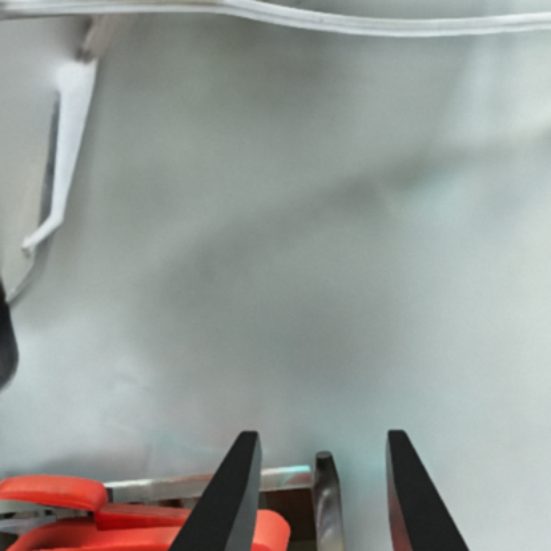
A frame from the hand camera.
Ignoring left-right and up-down, how far ahead of the fingers along the gripper's axis is the surface at (140, 9) (centimetres)? The forward offset of the surface at (140, 9) from the gripper's fingertips along the approach axis is 6.5 cm.
What is the forward (approach-axis) distance from the jaw tips to the surface at (137, 518) (centimetres)? In the gripper's forward direction, the gap from the tips to the surface at (137, 518) measures 1.0 cm.
Should the jaws be shifted right to match up with the surface at (137, 518)? True or false? False
Does the surface at (140, 9) lie on the left-hand or right-hand side of the gripper? For alignment with the surface at (140, 9), the direction of travel is left.
